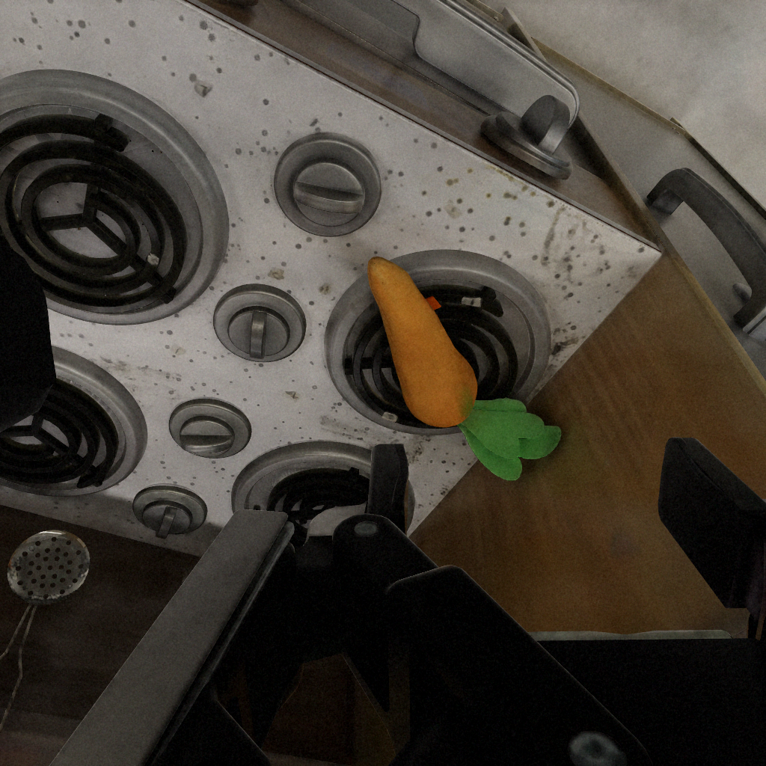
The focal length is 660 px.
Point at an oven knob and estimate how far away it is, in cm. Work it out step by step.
Location: (539, 135)
Endpoints: (528, 148), (557, 98)
Apparent span = sqrt((557 - 528)^2 + (148 - 98)^2) = 58 px
True span ≈ 3.2 cm
Depth = focal length * true span / apparent span = 660 * 3.2 / 58 = 36.4 cm
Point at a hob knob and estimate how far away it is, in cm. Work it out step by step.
Location: (314, 190)
Endpoints: (293, 191), (364, 191)
Apparent span = 364 - 293 = 71 px
True span ≈ 3.5 cm
Depth = focal length * true span / apparent span = 660 * 3.5 / 71 = 32.5 cm
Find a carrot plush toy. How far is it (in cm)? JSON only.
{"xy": [444, 393], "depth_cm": 35.1}
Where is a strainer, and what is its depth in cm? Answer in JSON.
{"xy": [18, 591], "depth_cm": 40.4}
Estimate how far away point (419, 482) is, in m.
0.48
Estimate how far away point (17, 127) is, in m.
0.29
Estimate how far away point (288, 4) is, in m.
0.37
